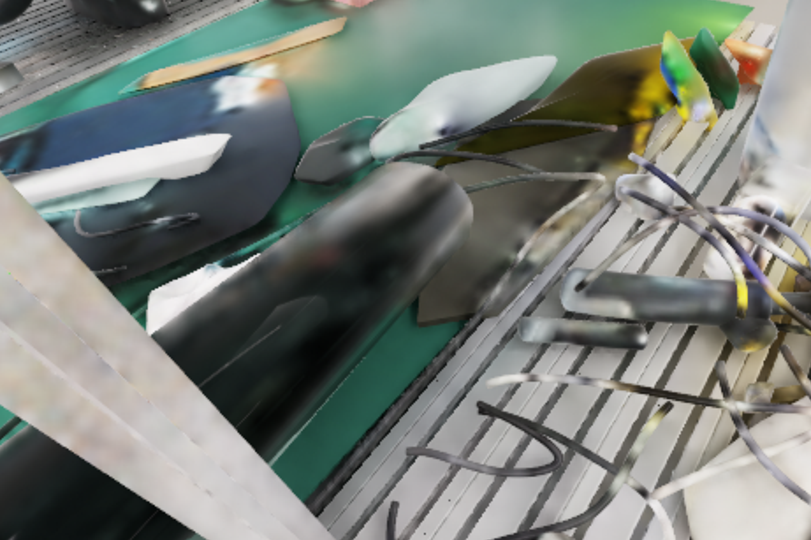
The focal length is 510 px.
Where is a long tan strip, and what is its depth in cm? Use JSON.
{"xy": [185, 72], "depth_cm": 67.9}
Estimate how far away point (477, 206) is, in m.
0.464
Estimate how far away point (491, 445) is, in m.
0.327
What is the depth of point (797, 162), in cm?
41.4
